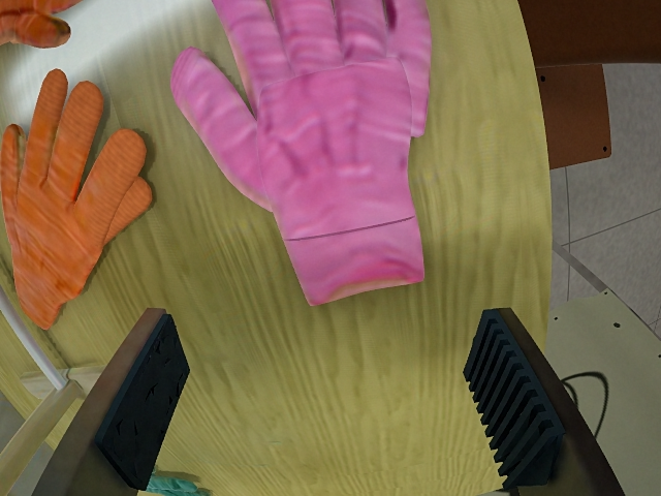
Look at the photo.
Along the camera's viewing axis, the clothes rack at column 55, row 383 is 20.3 cm out.
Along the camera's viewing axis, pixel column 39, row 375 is 22.6 cm out.
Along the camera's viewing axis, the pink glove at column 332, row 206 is 13.9 cm out.
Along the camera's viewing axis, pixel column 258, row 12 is 11.3 cm out.
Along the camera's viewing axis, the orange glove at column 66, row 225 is 15.3 cm out.
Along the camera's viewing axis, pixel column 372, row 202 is 13.8 cm out.
